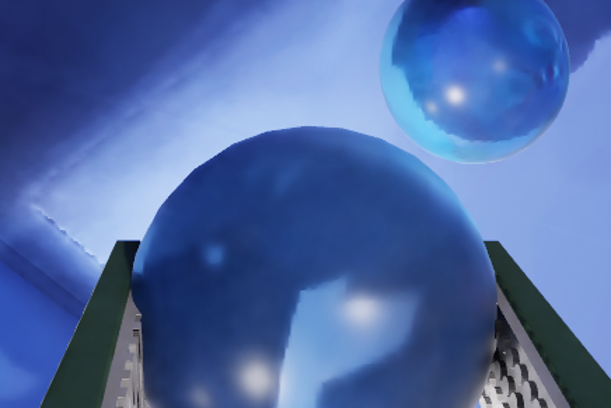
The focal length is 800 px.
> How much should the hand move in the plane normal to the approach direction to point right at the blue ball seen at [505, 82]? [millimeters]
You'd move 70 mm right and 14 mm up.
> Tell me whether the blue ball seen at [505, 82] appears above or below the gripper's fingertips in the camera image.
The blue ball seen at [505, 82] appears above the gripper's fingertips in the camera image.
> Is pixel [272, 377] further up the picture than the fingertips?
No.
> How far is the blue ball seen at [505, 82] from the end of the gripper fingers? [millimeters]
124 mm in a straight line.
